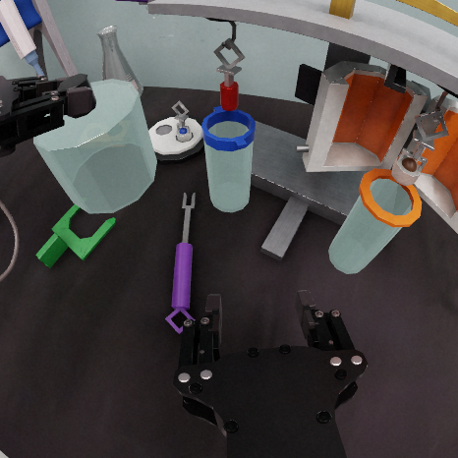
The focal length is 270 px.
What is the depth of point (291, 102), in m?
0.46
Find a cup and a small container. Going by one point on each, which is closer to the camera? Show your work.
Cup: at (224, 170), depth: about 25.2 cm
Small container: at (407, 177), depth: about 16.3 cm
Depths: 16.3 < 25.2
Closer to the camera: small container
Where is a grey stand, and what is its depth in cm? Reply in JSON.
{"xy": [358, 107], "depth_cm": 20.0}
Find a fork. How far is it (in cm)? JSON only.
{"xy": [179, 278], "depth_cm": 23.8}
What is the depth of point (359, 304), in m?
0.24
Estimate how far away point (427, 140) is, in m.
0.14
